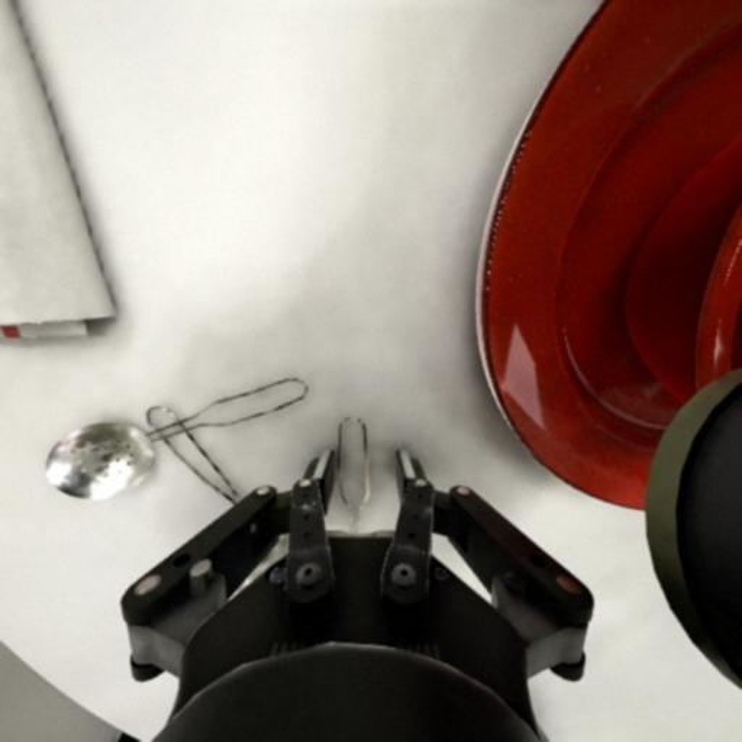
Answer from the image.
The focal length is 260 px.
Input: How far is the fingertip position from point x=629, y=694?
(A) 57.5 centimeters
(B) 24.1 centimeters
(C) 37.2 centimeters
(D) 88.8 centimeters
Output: C
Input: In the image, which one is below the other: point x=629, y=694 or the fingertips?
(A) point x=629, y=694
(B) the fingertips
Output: A
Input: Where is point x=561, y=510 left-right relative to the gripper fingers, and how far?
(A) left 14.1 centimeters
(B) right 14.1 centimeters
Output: B
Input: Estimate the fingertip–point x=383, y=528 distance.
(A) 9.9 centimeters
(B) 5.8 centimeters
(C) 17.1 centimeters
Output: B
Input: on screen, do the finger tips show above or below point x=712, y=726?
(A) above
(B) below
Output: A
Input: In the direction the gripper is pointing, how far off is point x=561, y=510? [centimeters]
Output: 0.9 centimeters
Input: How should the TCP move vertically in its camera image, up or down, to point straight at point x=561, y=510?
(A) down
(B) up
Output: A
